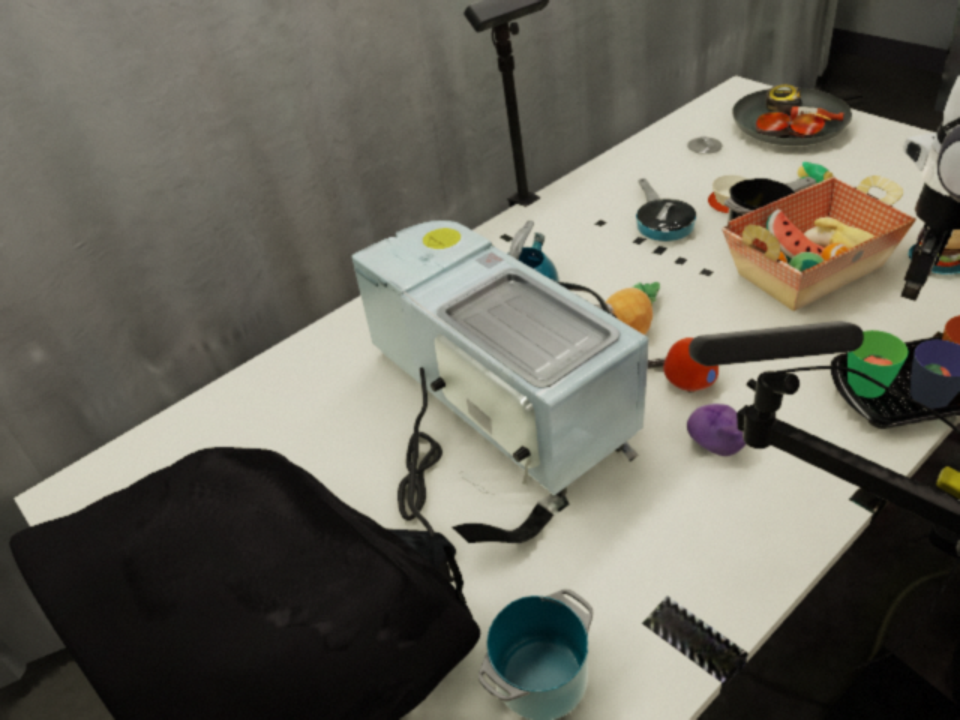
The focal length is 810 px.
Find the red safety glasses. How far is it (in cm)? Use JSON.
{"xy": [780, 129], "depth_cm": 177.1}
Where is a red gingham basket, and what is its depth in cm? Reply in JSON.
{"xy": [759, 243], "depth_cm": 144.8}
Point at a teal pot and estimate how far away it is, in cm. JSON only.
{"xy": [537, 659], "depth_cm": 95.7}
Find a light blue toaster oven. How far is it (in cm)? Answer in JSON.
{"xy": [441, 249], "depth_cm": 124.2}
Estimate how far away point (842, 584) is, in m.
1.822
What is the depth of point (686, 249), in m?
1.525
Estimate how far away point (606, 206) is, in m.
1.663
